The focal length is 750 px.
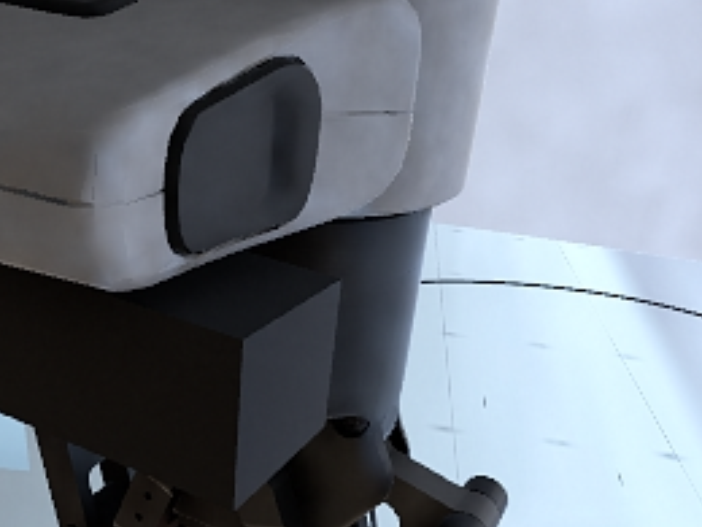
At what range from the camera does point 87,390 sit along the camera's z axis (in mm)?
101

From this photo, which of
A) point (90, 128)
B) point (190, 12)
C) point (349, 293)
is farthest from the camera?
point (349, 293)

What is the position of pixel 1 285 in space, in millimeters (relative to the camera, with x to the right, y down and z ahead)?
(-47, 3, 102)

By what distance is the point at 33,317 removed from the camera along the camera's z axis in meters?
0.101

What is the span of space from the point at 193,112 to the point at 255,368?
1.22 inches

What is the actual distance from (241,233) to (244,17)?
0.029 m

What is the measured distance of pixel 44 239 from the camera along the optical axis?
84 millimetres

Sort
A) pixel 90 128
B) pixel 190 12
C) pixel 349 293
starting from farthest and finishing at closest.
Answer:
pixel 349 293 > pixel 190 12 > pixel 90 128

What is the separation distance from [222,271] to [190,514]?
0.117m

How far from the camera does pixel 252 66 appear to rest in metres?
0.098

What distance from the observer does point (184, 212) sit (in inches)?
3.61

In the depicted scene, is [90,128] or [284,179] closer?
[90,128]

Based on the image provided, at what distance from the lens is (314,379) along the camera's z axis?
0.354 ft

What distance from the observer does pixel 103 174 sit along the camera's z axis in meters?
0.081

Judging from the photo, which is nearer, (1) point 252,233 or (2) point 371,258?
(1) point 252,233

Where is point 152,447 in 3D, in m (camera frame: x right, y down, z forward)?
(-0.026, 0.024, 0.098)

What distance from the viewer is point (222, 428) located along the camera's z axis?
9.2 centimetres

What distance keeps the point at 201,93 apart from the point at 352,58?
3.2cm

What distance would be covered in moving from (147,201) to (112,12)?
0.033 meters

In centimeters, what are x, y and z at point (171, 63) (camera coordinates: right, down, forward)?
(-2.1, -2.3, 9.2)

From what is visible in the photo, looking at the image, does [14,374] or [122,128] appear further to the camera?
[14,374]

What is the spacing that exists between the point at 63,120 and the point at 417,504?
0.406 ft

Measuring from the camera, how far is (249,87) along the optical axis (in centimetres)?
9.7
